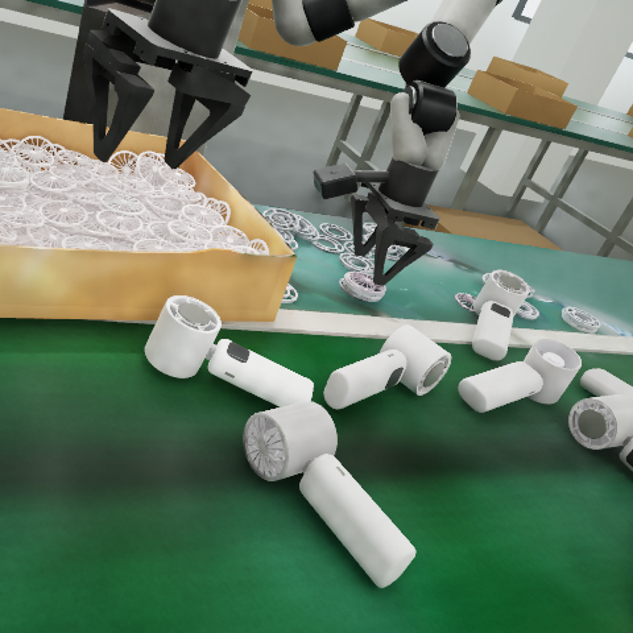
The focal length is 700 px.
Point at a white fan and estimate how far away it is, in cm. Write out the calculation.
Location: (344, 509)
Opposite edges: (261, 412), (410, 561)
Apparent size = sqrt((410 - 261)^2 + (561 - 412)^2) = 211 px
Physical size ≈ 15.0 cm
Distance from the camera = focal length * physical size / apparent size = 700 * 15.0 / 211 = 49.8 cm
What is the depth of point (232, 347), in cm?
63.5
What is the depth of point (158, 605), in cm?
42.9
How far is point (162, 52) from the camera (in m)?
0.47
